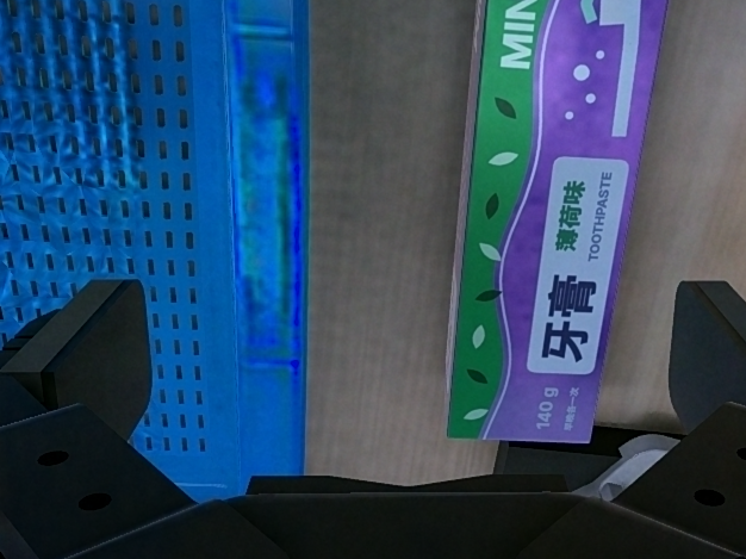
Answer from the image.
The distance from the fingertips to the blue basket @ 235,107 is 0.093 m.
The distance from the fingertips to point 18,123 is 0.233 m.
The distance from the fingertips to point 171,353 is 0.243 m.
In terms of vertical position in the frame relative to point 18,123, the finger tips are further down.
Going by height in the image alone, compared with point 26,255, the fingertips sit lower.
